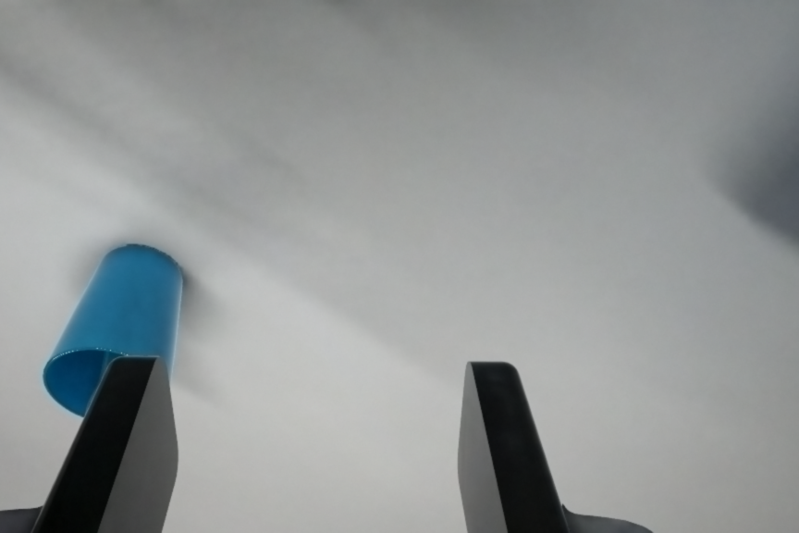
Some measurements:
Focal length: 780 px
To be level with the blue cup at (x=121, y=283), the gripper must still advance 138mm.
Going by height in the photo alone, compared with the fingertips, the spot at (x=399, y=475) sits lower.
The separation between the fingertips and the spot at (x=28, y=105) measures 177mm.
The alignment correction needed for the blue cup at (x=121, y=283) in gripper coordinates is 73mm left and 63mm down.
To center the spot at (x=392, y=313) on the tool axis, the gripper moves 22mm right and 94mm down.
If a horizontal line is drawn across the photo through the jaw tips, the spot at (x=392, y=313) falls above it.
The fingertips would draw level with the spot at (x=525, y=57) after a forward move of 140mm.
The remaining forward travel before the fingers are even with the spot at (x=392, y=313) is 167mm.
